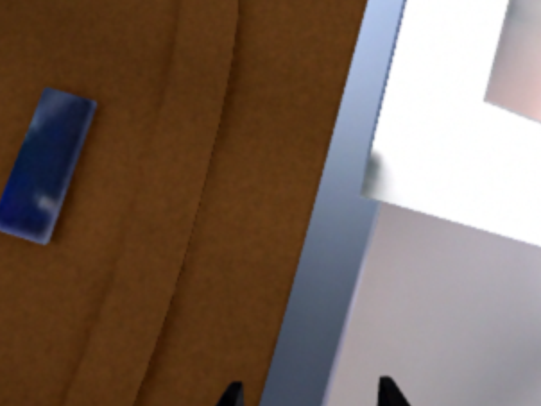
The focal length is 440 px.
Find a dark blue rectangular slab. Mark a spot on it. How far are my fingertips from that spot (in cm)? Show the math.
Where the fingertips would meet: at (310, 395), depth ≈ 12.2 cm
Dark blue rectangular slab: at (25, 183), depth ≈ 17.0 cm
Forward = object depth - fingertip depth = 17.0 - 12.2 = 4.8 cm
Right of the fingertips ≈ -11.0 cm
Down from the fingertips ≈ -5.5 cm
Total distance = sqrt(forward^2 + right^2 + down^2) = sqrt(4.8^2 + (-11.0)^2 + (-5.5)^2) = 13.2 cm
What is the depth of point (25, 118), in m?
0.176
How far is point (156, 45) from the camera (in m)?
0.181
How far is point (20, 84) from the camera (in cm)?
17.8
